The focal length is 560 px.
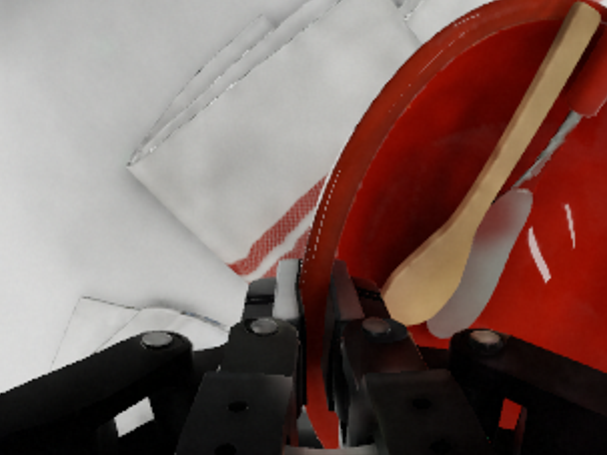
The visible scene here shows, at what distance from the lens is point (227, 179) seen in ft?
0.863

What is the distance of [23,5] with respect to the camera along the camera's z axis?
227mm

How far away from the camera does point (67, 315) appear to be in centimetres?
27.1

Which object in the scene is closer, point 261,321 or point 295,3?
point 261,321

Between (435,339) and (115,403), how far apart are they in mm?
149

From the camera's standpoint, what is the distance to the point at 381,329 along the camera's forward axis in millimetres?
96

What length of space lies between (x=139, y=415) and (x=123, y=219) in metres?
0.112

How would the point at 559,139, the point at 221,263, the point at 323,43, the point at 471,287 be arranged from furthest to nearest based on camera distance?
1. the point at 221,263
2. the point at 323,43
3. the point at 471,287
4. the point at 559,139

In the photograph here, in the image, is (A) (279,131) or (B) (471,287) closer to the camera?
(B) (471,287)

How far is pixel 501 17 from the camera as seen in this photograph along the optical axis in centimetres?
12.2

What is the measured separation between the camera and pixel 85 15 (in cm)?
23.6

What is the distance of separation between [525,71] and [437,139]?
1.50 inches

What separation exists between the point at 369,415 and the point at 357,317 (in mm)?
36

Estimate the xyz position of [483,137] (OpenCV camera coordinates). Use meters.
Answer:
(0.065, -0.032, 0.192)

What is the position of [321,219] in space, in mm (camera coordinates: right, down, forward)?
(4, -2, 117)

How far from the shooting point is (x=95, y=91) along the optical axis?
247 millimetres

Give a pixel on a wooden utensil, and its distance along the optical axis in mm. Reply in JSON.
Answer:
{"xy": [421, 275], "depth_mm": 177}

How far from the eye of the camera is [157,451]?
93 mm
